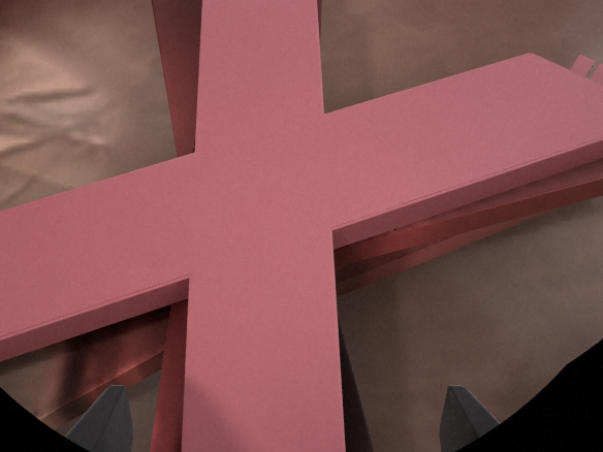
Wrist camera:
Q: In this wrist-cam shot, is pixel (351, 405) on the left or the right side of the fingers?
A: Right.
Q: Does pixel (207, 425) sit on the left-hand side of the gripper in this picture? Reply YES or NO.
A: YES.
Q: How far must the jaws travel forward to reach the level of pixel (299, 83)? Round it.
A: Roughly 9cm.
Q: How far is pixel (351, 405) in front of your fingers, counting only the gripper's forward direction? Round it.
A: Roughly 3cm.
